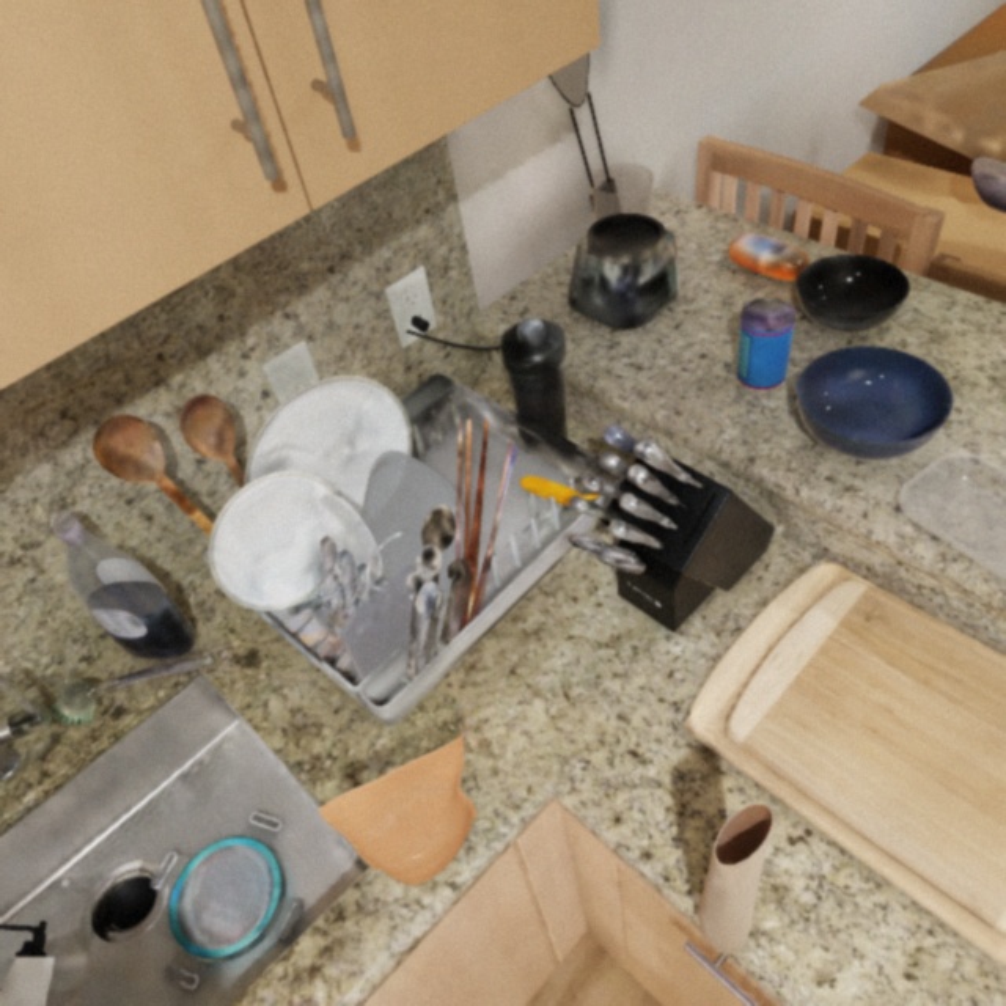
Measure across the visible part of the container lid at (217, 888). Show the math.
Real span ≈ 15.0 cm
Opposite edges: (200, 852), (247, 952)
Apparent span = √((247 − 200)² + (952 − 852)²) = 110 px
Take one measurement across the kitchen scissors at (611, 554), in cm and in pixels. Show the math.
Real span ≈ 9.9 cm
Opposite edges: (567, 538), (646, 568)
Apparent span = √((646 − 567)² + (568 − 538)²) = 85 px
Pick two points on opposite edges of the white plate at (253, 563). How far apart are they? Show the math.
Real span ≈ 18.9 cm
Opposite edges: (259, 609), (281, 471)
Apparent span = √((281 − 259)² + (609 − 471)²) = 140 px
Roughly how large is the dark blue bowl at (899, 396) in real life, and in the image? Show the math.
Real span ≈ 19.0 cm
Opposite edges: (797, 403), (952, 403)
Apparent span = 952 − 797 = 155 px
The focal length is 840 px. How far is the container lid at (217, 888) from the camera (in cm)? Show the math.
Distance from the camera = focal length × real span ÷ apparent span = 840 × 15.0 ÷ 110 = 114.5 cm
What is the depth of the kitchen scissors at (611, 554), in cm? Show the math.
Distance from the camera = focal length × real span ÷ apparent span = 840 × 9.9 ÷ 85 = 97.8 cm
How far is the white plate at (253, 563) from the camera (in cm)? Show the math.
Distance from the camera = focal length × real span ÷ apparent span = 840 × 18.9 ÷ 140 = 113.4 cm
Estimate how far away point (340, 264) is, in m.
1.173
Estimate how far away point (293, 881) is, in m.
1.114
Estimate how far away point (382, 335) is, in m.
1.292
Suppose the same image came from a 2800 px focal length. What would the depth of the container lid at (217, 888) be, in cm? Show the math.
Distance from the camera = focal length × real span ÷ apparent span = 2800 × 15.0 ÷ 110 = 381.8 cm
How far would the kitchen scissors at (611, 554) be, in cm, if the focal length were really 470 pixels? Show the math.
Distance from the camera = focal length × real span ÷ apparent span = 470 × 9.9 ÷ 85 = 54.7 cm
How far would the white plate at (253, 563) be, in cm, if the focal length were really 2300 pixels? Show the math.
Distance from the camera = focal length × real span ÷ apparent span = 2300 × 18.9 ÷ 140 = 310.5 cm
